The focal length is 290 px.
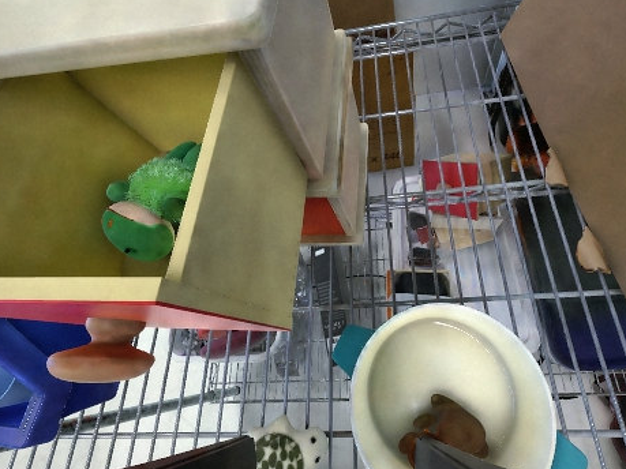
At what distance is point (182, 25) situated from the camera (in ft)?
0.345

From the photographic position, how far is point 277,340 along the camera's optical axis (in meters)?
0.742

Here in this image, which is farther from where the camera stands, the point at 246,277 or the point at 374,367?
the point at 374,367

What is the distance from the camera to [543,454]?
14.8cm

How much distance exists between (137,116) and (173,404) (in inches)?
29.06

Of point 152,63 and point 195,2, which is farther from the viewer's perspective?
point 152,63

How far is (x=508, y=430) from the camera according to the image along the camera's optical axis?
195mm

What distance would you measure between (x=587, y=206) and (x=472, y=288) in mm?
429

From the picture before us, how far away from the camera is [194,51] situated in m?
0.111

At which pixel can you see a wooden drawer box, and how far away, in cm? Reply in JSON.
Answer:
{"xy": [347, 220], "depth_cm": 25.4}

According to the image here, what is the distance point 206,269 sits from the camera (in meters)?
0.098

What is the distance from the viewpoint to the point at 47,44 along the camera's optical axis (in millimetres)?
122

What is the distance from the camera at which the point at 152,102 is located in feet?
0.617

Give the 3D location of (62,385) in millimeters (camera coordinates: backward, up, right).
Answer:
(-249, -111, -177)

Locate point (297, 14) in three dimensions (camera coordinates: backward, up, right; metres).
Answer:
(-0.155, 0.112, -0.005)

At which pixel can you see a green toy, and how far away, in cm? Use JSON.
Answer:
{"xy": [162, 195], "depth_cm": 17.9}

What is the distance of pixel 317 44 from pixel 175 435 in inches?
13.10

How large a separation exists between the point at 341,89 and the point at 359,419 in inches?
9.25

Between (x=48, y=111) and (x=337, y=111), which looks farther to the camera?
(x=337, y=111)
